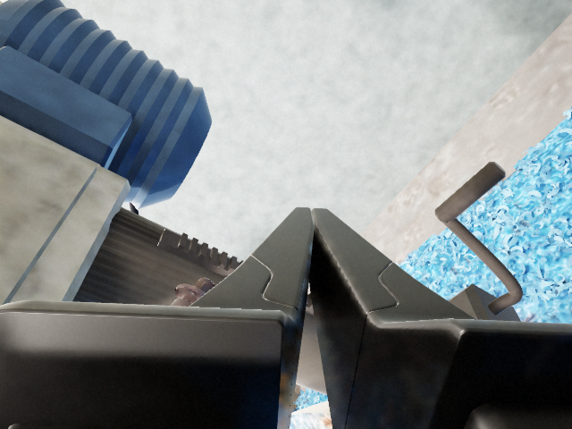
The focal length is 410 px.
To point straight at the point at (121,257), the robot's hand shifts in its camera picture down.
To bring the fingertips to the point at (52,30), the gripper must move 24.4 cm left, 2.0 cm up and 35.4 cm forward.
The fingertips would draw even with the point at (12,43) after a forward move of 32.7 cm.
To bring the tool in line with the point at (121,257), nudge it left.
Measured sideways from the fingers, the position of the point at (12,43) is 27.2 cm left.
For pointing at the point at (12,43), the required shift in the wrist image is up.
